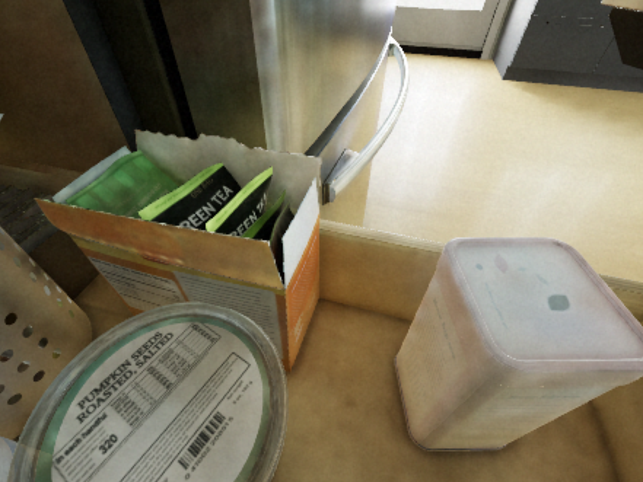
Check: the point at (131, 140) nearer than 5 inches to camera? Answer yes or no.
no
Need to know if the point at (130, 409) is further from the camera than the point at (302, 468). Answer yes or no.
no
How far into the scene is the point at (166, 165), counting from the camera? I need it in inches.
8.4
What's the distance to the point at (47, 373) from the camera position? I need it in inches.
7.8
please estimate depth for the point at (573, 332)
I need it in inches.
4.8
